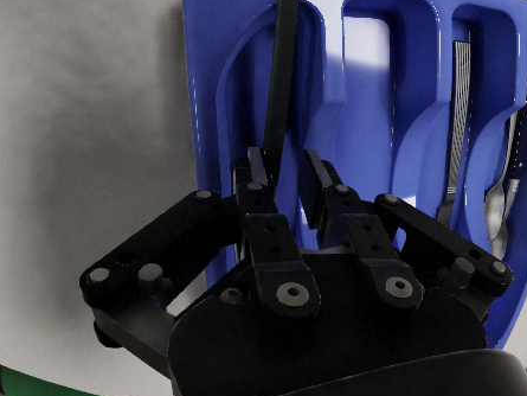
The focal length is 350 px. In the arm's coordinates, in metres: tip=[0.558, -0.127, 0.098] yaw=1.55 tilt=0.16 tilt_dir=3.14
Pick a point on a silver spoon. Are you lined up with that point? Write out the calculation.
Silver spoon: at (493, 198)
Spot straight below the gripper: (273, 153)
Offset right in the image ≈ 0.197 m
Offset up in the image ≈ -0.036 m
Image right, in the arm's axes = (cos(yaw), sin(yaw)) = (cos(1.55), sin(1.55)) = (0.021, 1.000)
Image up, in the arm's axes = (-sin(yaw), cos(yaw)) = (-1.000, 0.021)
Move = offset right · image right + offset up · image up = 0.197 · (0.021, 1.000) + (-0.036) · (-1.000, 0.021) = (0.040, 0.196) m
Target = tip + move = (0.558, -0.127) + (0.040, 0.196) = (0.598, 0.069) m
Length of the move = √(0.040² + 0.196²) = 0.200 m
Lined up (within 0.02 m)? 0.200 ≥ 0.02, so no
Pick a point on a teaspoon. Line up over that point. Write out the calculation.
Teaspoon: at (518, 160)
Spot straight below the gripper: (273, 153)
Offset right in the image ≈ 0.208 m
Offset up in the image ≈ 0.000 m
Image right, in the arm's axes = (cos(yaw), sin(yaw)) = (cos(1.55), sin(1.55)) = (0.021, 1.000)
Image up, in the arm's axes = (-sin(yaw), cos(yaw)) = (-1.000, 0.021)
Move = offset right · image right + offset up · image up = 0.208 · (0.021, 1.000) + 0.000 · (-1.000, 0.021) = (0.004, 0.208) m
Target = tip + move = (0.558, -0.127) + (0.004, 0.208) = (0.562, 0.081) m
Length of the move = √(0.004² + 0.208²) = 0.208 m
Lined up before moving (within 0.02 m)? 0.208 ≥ 0.02, so no
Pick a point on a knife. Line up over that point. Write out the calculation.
Knife: at (463, 66)
Spot straight below the gripper: (273, 153)
Offset right in the image ≈ 0.136 m
Offset up in the image ≈ 0.063 m
Image right, in the arm's axes = (cos(yaw), sin(yaw)) = (cos(1.55), sin(1.55)) = (0.021, 1.000)
Image up, in the arm's axes = (-sin(yaw), cos(yaw)) = (-1.000, 0.021)
Move = offset right · image right + offset up · image up = 0.136 · (0.021, 1.000) + 0.063 · (-1.000, 0.021) = (-0.060, 0.137) m
Target = tip + move = (0.558, -0.127) + (-0.060, 0.137) = (0.498, 0.010) m
Length of the move = √((-0.060)² + 0.137²) = 0.150 m
Lined up before moving (within 0.02 m)? 0.150 ≥ 0.02, so no
